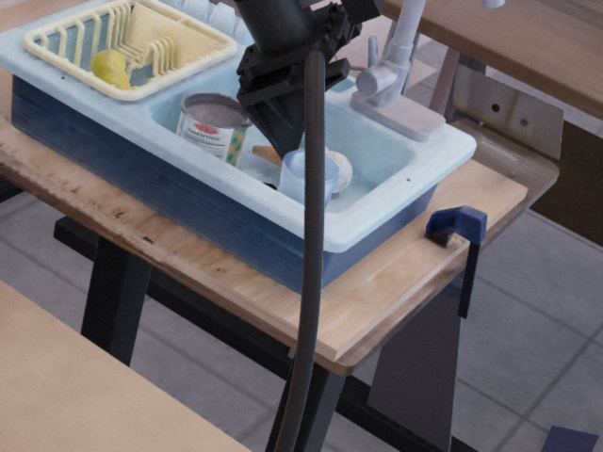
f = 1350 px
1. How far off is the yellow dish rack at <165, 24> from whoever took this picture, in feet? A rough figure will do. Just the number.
4
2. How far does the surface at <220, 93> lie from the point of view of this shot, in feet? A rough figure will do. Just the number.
4
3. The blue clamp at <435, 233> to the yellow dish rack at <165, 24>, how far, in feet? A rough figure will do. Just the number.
1
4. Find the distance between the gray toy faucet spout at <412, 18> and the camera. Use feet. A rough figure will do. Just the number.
4
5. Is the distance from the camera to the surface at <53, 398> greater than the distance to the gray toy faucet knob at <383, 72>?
No
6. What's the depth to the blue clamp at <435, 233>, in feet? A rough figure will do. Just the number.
4
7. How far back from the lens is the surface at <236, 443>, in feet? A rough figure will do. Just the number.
3
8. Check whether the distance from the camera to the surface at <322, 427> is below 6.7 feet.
Yes
